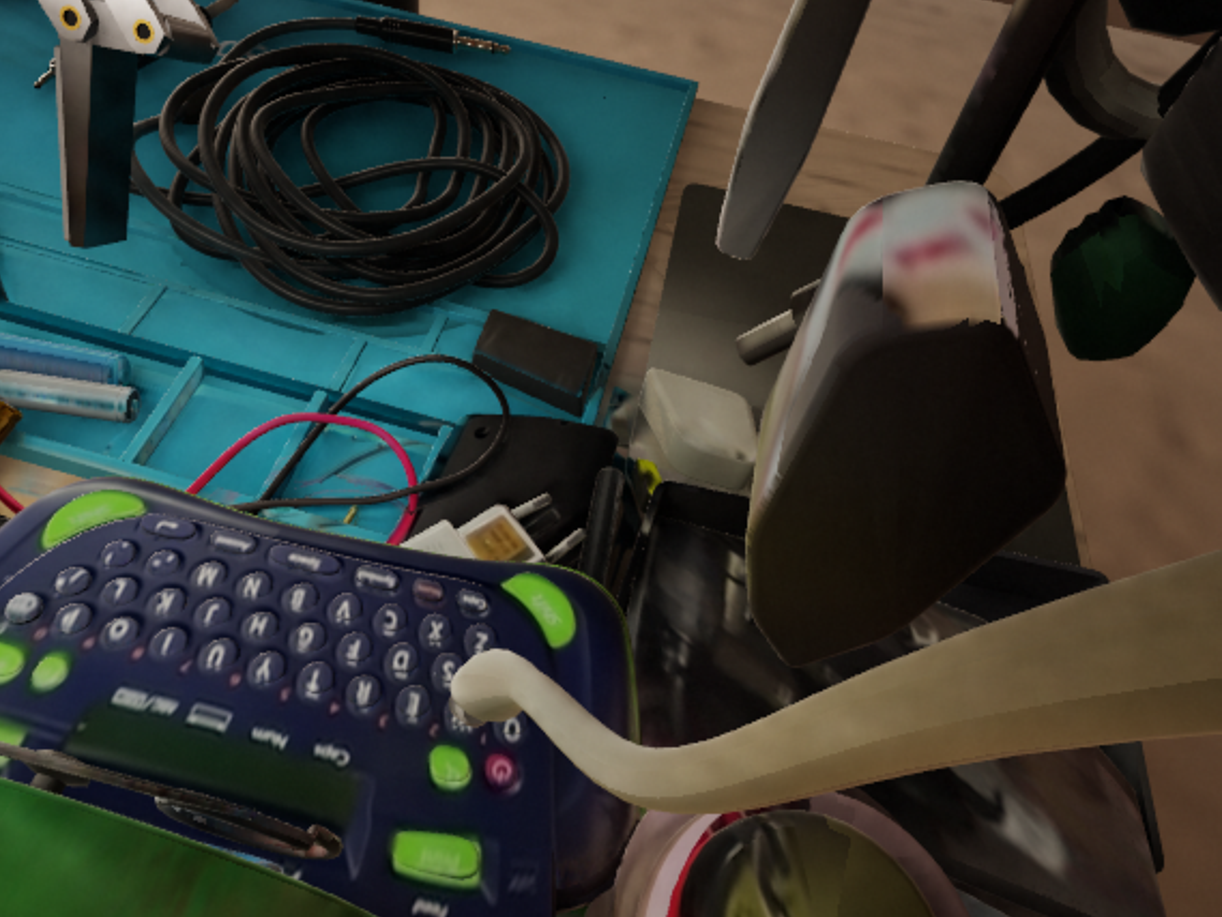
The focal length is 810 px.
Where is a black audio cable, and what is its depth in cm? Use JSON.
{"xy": [314, 84], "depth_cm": 43.1}
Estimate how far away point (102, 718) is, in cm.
15.8
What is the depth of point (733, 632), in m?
0.258
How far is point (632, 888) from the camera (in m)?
0.153
